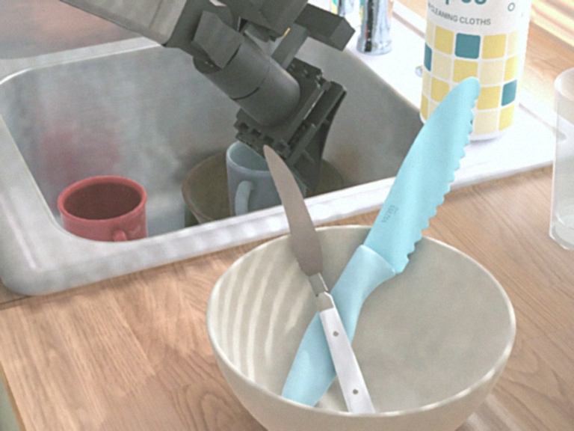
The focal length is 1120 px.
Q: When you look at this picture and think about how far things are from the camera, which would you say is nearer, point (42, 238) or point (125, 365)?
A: point (125, 365)
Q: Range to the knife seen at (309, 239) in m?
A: 0.774
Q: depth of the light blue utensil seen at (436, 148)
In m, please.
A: 0.801
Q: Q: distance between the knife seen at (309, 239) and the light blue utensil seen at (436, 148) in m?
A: 0.115
